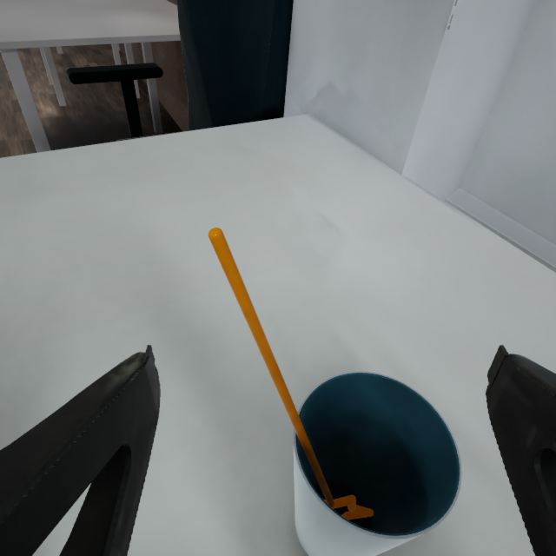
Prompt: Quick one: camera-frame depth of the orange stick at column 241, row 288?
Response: 11.9 centimeters

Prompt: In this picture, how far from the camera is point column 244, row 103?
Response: 102.3 centimeters

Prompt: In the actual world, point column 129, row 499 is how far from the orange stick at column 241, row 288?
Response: 6.2 centimeters

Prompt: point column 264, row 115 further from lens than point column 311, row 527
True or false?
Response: true

